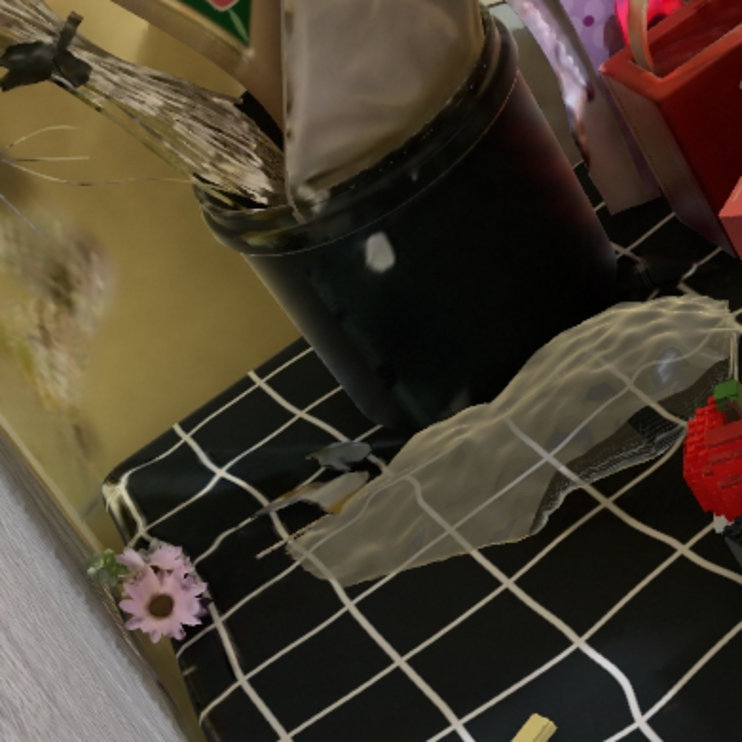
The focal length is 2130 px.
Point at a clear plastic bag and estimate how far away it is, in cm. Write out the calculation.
Pixel: (678, 350)
Endpoints: (338, 583), (728, 311)
Span in the image = sqrt((728 - 338)**2 + (583 - 311)**2) = 475 px
True span ~ 16.8 cm
Depth = focal length * true span / span in the image = 2130 * 16.8 / 475 = 75.3 cm
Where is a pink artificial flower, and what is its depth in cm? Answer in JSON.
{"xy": [162, 610], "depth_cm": 78.1}
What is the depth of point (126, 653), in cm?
74.6
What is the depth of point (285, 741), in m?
0.713
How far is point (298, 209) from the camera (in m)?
0.749
